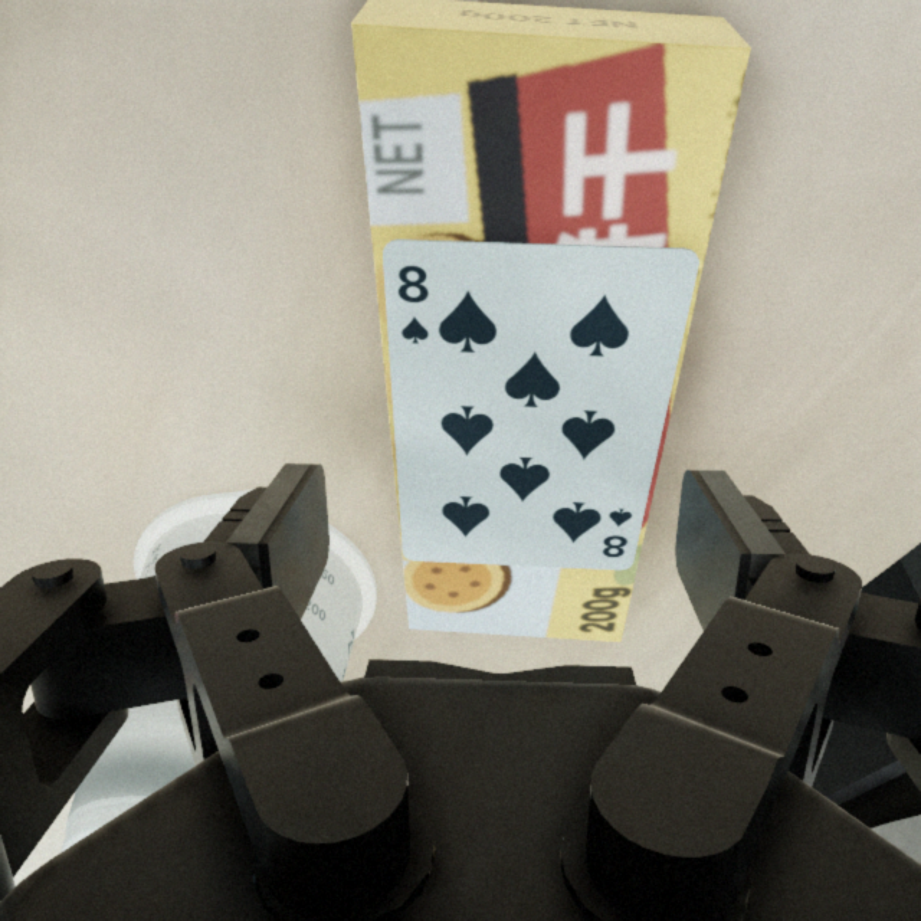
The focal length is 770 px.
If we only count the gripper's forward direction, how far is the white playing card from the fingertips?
Along where the gripper points, the separation between its tips and the white playing card is 1.4 centimeters.
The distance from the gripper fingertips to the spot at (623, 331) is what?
The separation between the fingertips and the spot at (623, 331) measures 4.2 centimeters.
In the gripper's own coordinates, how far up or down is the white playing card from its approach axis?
Relative to where the jaws point in the wrist view, the white playing card is 1.6 centimeters up.
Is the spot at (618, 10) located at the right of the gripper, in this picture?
yes
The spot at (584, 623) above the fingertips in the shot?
No.
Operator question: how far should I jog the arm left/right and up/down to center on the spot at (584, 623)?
The gripper is lined up with the spot at (584, 623) once it moves 2.4 centimeters to the right and 5.2 centimeters down.
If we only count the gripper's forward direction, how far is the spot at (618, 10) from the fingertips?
Ignoring sideways offset, the spot at (618, 10) is ahead of the fingertips along the gripper's pointing direction by 1.3 centimeters.
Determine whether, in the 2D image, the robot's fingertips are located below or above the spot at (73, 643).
In the 2D image, the robot's fingertips are above the spot at (73, 643).
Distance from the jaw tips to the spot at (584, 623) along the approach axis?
The spot at (584, 623) lies ahead of the gripper tips, along the gripper axis, by 4.0 centimeters.
